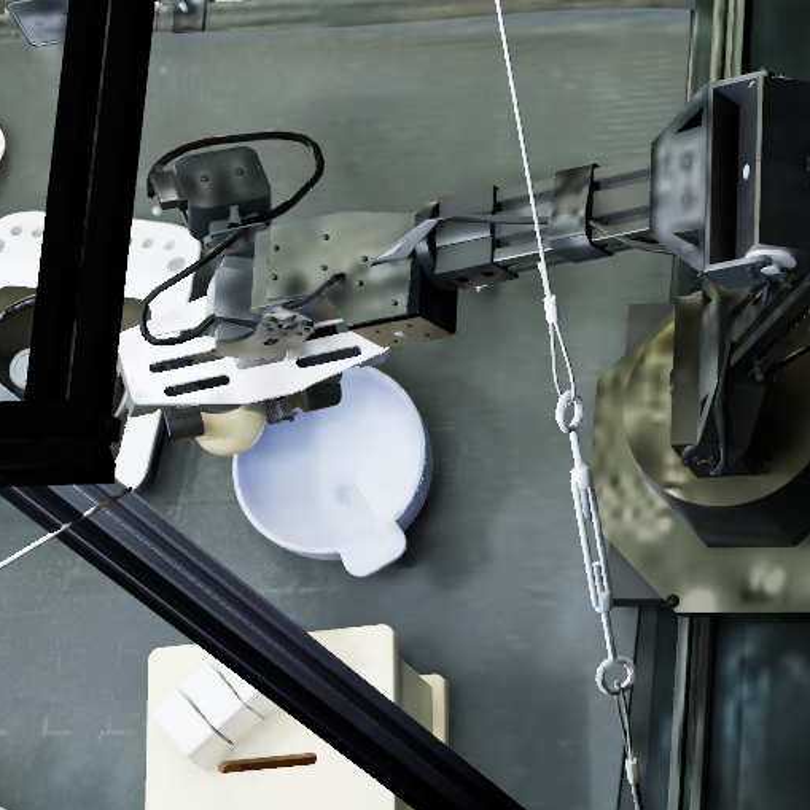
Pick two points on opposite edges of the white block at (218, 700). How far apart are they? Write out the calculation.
Real size: about 5.0 cm
Edge pixels: (193, 673), (249, 734)
Size in the image = sqrt((249 - 193)^2 + (734 - 673)^2) = 83 px
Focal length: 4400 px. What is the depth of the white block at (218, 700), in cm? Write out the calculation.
Distance from the camera = focal length * real size / size in the image = 4400 * 5.0 / 83 = 265.1 cm
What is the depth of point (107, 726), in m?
2.674
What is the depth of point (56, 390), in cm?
127.4
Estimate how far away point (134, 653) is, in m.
2.685
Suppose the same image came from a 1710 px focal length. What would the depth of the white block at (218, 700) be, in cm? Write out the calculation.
Distance from the camera = focal length * real size / size in the image = 1710 * 5.0 / 83 = 103.0 cm
